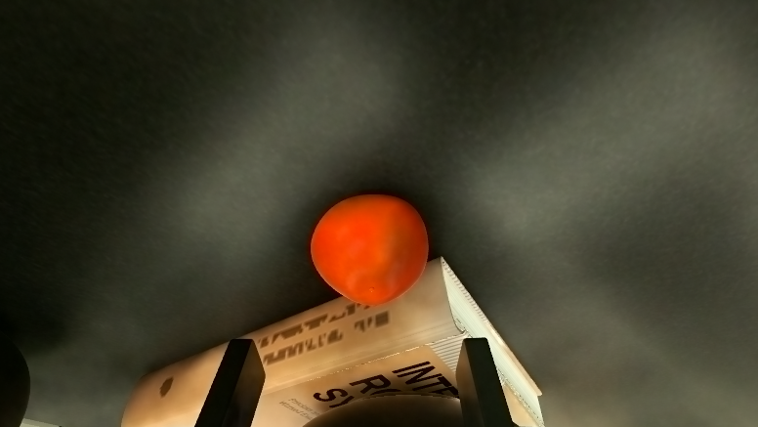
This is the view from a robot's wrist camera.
Input: Looking at the red toy tomato at <357, 265>, how wide is it, in millimetres? Just the number.
Output: 45
